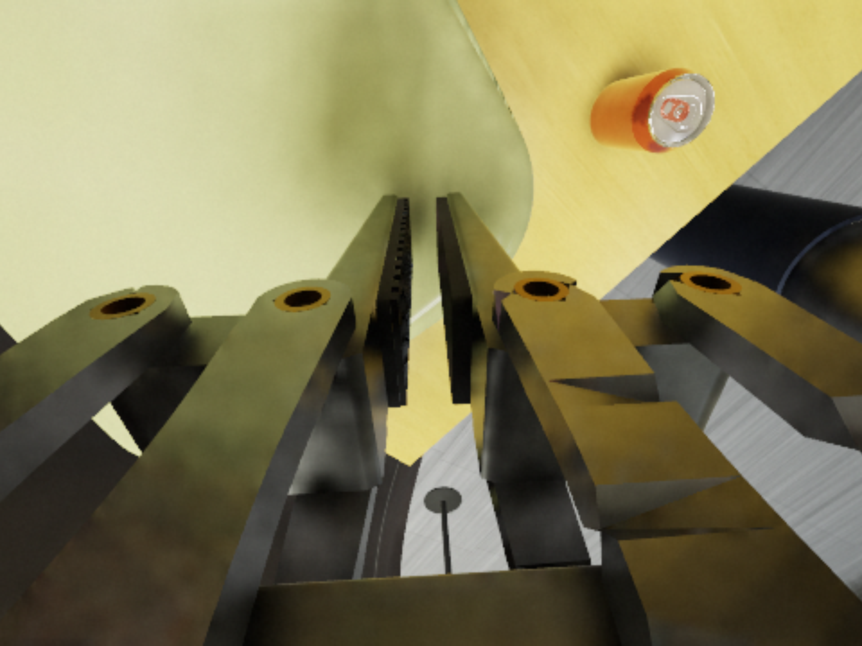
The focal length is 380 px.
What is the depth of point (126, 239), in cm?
12.9
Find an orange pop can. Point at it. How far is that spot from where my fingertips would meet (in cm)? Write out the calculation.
Where the fingertips would meet: pixel (423, 233), depth ≈ 11.0 cm
Orange pop can: pixel (677, 115), depth ≈ 31.5 cm
Forward = object depth − fingertip depth = 31.5 − 11.0 = 20.5 cm
Right of the fingertips ≈ 20.2 cm
Down from the fingertips ≈ -14.6 cm
Total distance = √(forward² + right² + down²) = √(20.5² + 20.2² + (-14.6)²) = 32.3 cm
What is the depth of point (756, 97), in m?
0.41
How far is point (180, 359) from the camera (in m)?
0.04
